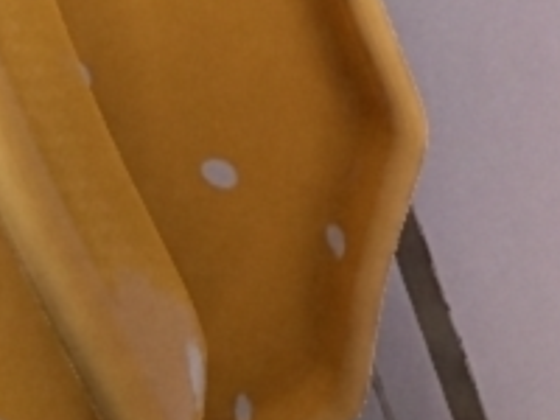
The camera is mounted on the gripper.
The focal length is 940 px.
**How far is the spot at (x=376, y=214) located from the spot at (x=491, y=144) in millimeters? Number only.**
315

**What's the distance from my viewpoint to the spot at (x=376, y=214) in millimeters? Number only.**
144

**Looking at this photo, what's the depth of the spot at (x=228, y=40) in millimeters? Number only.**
159

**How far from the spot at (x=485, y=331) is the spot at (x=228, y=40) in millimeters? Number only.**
308

